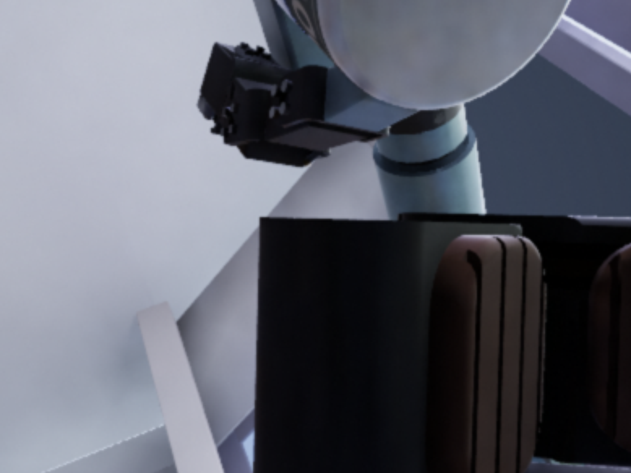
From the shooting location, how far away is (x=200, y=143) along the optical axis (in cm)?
205.3

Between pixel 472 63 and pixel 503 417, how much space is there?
140 millimetres

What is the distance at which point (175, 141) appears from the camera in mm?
2025

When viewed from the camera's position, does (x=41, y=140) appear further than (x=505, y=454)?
Yes

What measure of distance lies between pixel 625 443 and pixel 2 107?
6.357 feet

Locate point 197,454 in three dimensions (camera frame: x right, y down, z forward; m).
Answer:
(-0.289, 0.532, 1.876)

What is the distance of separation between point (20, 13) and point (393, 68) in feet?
5.70

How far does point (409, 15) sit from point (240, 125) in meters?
0.11

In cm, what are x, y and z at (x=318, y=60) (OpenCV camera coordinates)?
(0.1, -6.8, 30.0)

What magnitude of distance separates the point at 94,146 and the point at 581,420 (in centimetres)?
199.0

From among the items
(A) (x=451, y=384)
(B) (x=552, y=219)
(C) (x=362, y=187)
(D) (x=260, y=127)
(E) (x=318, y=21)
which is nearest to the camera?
(A) (x=451, y=384)

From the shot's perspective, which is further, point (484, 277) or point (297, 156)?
point (297, 156)

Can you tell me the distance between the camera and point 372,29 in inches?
6.50

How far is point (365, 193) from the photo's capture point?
1995 millimetres

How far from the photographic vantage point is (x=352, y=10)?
16.1 cm

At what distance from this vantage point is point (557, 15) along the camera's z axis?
18.0 cm

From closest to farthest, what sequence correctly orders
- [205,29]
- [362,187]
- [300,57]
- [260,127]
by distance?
[260,127], [300,57], [205,29], [362,187]

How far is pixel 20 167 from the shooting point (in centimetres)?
191.3

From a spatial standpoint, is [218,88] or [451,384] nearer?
[451,384]

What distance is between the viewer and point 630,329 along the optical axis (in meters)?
0.06

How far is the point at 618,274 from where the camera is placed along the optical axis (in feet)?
0.21

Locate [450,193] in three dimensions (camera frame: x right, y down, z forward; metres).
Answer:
(0.061, -0.020, 0.354)
